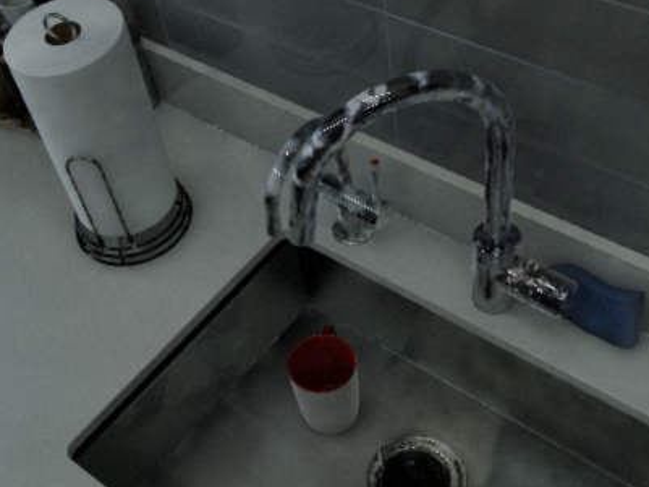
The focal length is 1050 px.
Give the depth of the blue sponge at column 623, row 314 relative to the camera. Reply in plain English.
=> The blue sponge at column 623, row 314 is at a depth of 1.2 metres.
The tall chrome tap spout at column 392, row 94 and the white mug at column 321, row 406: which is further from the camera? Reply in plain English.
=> Of the tall chrome tap spout at column 392, row 94 and the white mug at column 321, row 406, the one farther from the camera is the white mug.
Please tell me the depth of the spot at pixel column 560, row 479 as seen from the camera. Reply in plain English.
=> Along the camera's viewing axis, the spot at pixel column 560, row 479 is 1.3 metres out.
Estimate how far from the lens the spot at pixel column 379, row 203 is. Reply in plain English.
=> The spot at pixel column 379, row 203 appears at a camera distance of 1.3 metres.
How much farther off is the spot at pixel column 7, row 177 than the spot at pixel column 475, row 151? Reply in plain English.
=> Depth-wise, the spot at pixel column 7, row 177 exceeds the spot at pixel column 475, row 151 by 0.3 metres.
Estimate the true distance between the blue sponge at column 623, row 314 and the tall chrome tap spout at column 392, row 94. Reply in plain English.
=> A straight line from the blue sponge at column 623, row 314 to the tall chrome tap spout at column 392, row 94 would be 0.4 metres long.
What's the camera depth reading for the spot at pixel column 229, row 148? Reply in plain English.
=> From the lens, the spot at pixel column 229, row 148 is about 1.5 metres away.
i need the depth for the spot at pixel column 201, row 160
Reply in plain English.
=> The distance between the lens and the spot at pixel column 201, row 160 is 1.5 metres.
